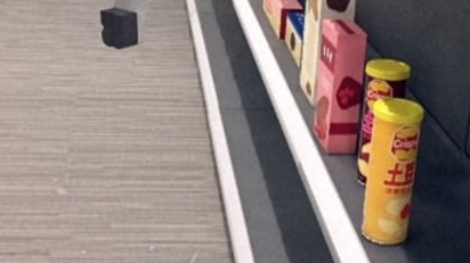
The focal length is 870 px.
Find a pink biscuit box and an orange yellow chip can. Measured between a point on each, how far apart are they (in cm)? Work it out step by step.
Pink biscuit box: pixel (341, 113), depth ~ 160.1 cm
Orange yellow chip can: pixel (392, 220), depth ~ 128.1 cm
Gap across the image ~ 13.3 cm
Depth gap = 160.1 - 128.1 = 32.0 cm
Total distance = sqrt(gap across the image**2 + depth gap**2) = sqrt(13.3**2 + 32.0**2) = 34.7 cm
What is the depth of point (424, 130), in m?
1.748
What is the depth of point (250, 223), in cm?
213.4
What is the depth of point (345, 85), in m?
1.585
